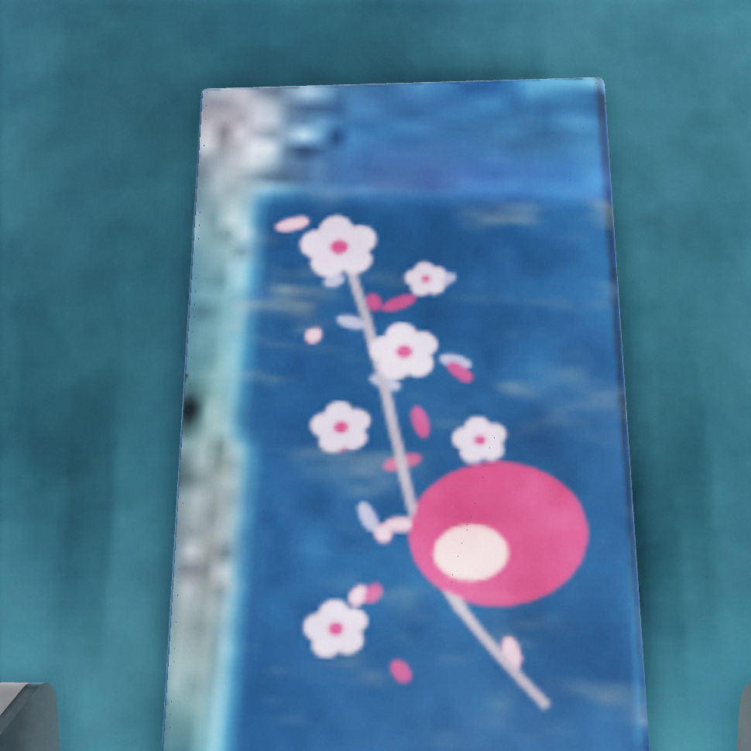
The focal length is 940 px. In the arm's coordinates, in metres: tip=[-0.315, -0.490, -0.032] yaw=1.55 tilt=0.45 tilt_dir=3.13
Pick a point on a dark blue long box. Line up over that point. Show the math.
Dark blue long box: pixel (440, 518)
Spot straight below the gripper: (398, 729)
Gap right in the picture ≈ 0.004 m
Gap up in the picture ≈ 0.026 m
Picture right, in the arm's axes = (cos(yaw), sin(yaw)) = (cos(1.55), sin(1.55)) = (0.021, 1.000)
Picture up, in the arm's axes = (-sin(yaw), cos(yaw)) = (-1.000, 0.021)
Move = gap right × picture right + gap up × picture up = 0.004 × (0.021, 1.000) + 0.026 × (-1.000, 0.021) = (-0.026, 0.005) m
Target = tip + move = (-0.315, -0.490) + (-0.026, 0.005) = (-0.341, -0.485) m
Distance to move = √((-0.026)² + 0.005²) = 0.026 m
Already lined up (within 0.02 m)? 0.026 ≥ 0.02, so no
